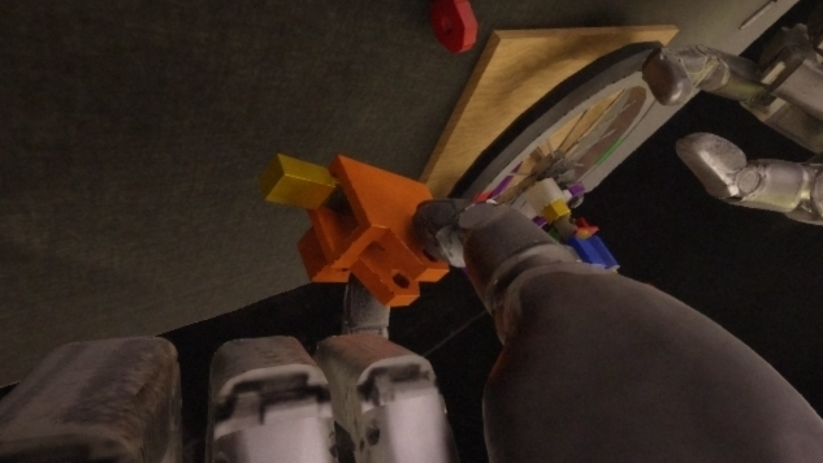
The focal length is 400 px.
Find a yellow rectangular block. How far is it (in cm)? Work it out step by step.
Location: (285, 177)
Opposite edges: (304, 208), (312, 163)
Size in the image = √((312 - 304)² + (208 - 163)²) = 46 px
True size ≈ 1.4 cm
Distance = focal length × true size / size in the image = 400 × 1.4 / 46 = 12.2 cm
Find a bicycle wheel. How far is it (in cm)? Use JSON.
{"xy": [523, 107], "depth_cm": 34.0}
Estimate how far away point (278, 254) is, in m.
0.311
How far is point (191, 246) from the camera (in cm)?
23.9
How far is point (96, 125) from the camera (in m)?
0.149
